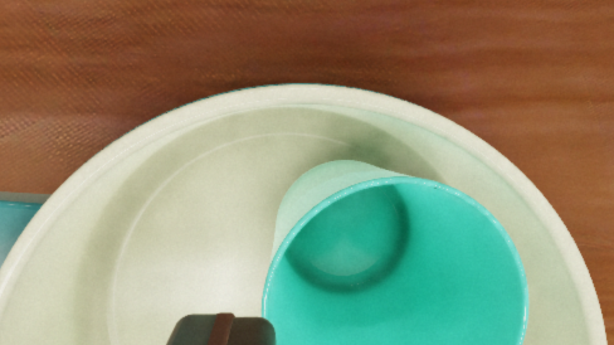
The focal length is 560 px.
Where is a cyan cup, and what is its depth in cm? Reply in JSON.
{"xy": [359, 282], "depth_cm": 16.2}
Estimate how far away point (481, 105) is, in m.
0.17
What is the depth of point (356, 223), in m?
0.16
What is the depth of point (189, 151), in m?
0.16
